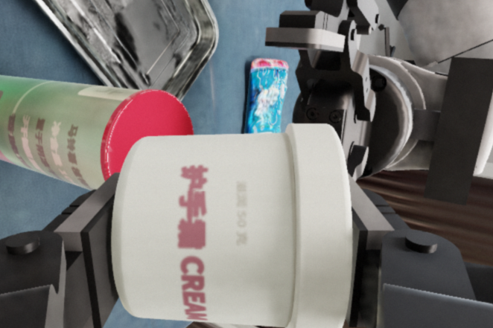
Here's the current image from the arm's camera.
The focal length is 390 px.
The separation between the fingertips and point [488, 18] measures 28 centimetres.
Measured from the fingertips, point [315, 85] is 12 centimetres away.
